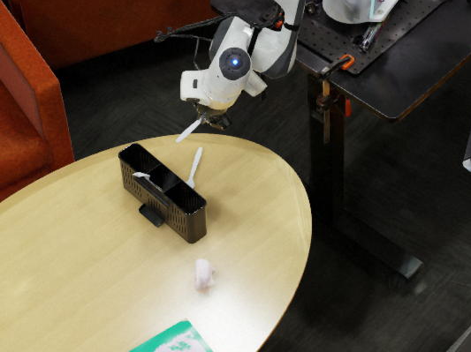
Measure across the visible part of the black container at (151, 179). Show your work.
Real size: about 28.0 cm
Edges: (119, 152), (206, 227)
Size in the image = sqrt((206 - 119)^2 + (227 - 152)^2) = 115 px
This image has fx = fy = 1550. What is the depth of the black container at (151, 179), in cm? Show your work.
Depth = focal length * real size / size in the image = 1550 * 28.0 / 115 = 377.4 cm
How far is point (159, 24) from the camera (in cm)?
452.4
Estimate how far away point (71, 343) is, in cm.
344.8
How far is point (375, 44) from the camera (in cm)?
371.1
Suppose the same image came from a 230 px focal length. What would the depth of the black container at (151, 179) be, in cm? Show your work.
Depth = focal length * real size / size in the image = 230 * 28.0 / 115 = 56.0 cm
